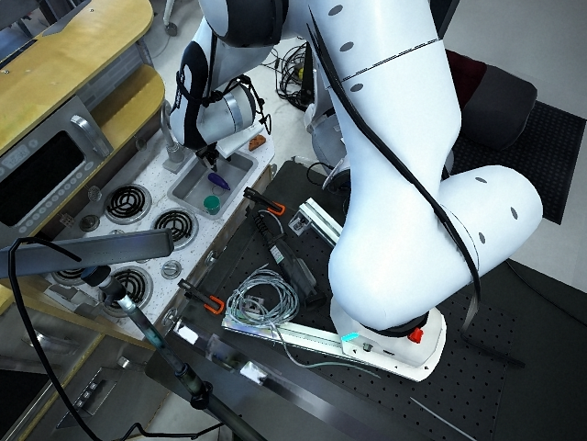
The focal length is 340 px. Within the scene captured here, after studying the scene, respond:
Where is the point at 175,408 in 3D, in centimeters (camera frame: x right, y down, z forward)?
(-43.3, 68.9, 125.2)

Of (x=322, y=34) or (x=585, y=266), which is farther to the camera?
(x=585, y=266)

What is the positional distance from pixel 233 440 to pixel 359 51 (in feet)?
3.934

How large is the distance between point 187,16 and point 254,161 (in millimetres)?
1819

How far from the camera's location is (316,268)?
0.763 metres

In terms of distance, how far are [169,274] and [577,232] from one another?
184.5 cm

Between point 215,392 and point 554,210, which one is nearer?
point 215,392

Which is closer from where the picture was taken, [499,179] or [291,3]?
[291,3]

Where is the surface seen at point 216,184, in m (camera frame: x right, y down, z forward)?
(-0.248, -0.117, 1.101)

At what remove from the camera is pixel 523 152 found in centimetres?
185.1

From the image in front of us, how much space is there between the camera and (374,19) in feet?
0.886

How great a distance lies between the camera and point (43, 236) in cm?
91.0

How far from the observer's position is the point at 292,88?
2.025 m

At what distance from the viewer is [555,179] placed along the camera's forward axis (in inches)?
69.78

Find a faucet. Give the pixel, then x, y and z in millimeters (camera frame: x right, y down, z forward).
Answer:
[165,132], at (-356, -244, 948)

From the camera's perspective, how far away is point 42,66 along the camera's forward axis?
2.145 feet

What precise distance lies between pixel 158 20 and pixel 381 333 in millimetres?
2534

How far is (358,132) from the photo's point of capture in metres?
0.313
